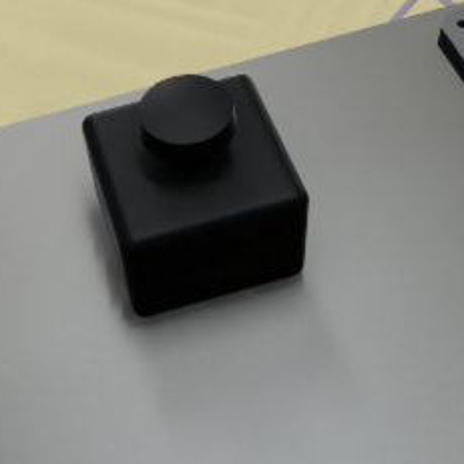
1. The emergency stop box at column 246, row 209: how wide?
8.2 cm
